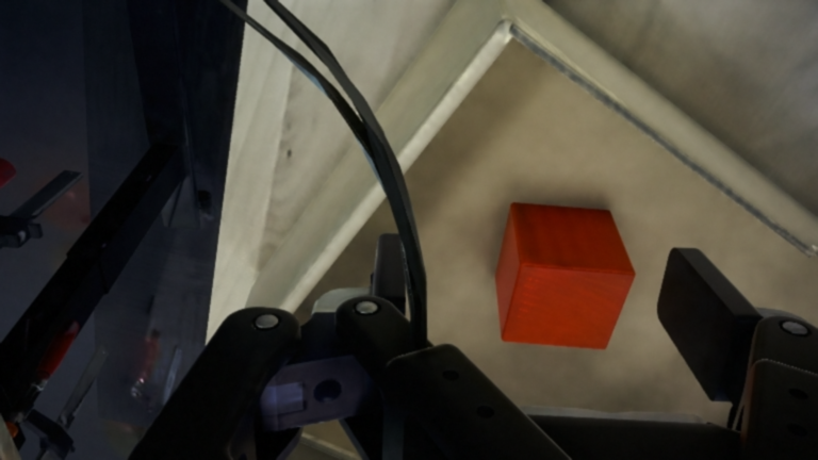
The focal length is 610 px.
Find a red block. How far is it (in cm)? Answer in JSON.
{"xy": [560, 293], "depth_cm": 27.7}
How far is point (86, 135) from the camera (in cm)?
131.3
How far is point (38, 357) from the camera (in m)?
0.796
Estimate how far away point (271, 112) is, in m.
0.291
